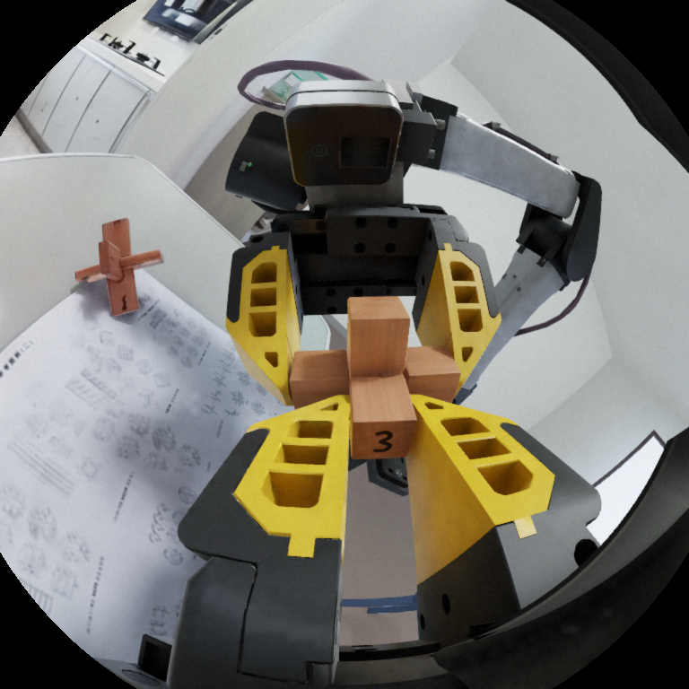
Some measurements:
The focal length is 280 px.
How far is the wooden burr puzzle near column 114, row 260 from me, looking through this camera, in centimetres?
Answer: About 16.4 cm
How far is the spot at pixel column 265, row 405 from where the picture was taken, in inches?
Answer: About 11.3 in
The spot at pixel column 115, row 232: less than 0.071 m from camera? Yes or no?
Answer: No
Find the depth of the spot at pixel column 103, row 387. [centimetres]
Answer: About 15.1 cm
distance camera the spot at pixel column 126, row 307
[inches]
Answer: About 7.6 in
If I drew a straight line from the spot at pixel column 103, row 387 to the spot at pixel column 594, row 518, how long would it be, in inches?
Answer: About 10.1 in
